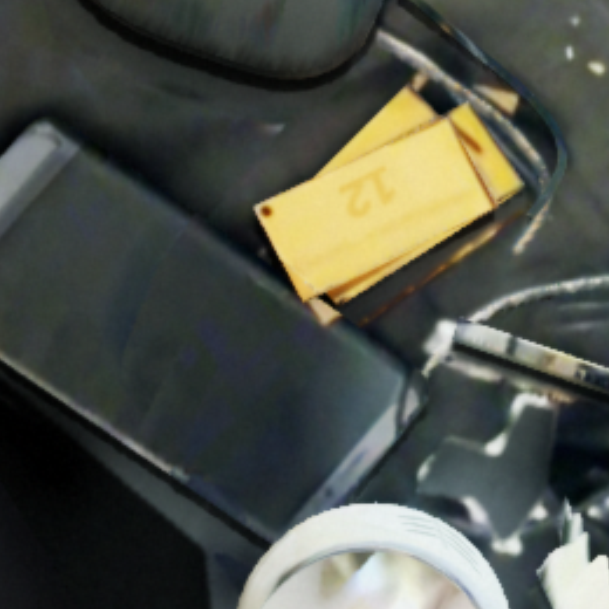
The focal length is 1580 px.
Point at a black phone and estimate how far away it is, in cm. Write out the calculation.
Location: (209, 361)
Endpoints: (100, 428), (233, 239)
Span in the image = sqrt((233 - 100)**2 + (428 - 239)**2) = 231 px
Actual span ~ 7.4 cm
Distance = focal length * actual span / span in the image = 1580 * 7.4 / 231 = 50.6 cm
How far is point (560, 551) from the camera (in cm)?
50.2
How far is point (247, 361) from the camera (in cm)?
50.5
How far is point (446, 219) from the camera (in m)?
0.506
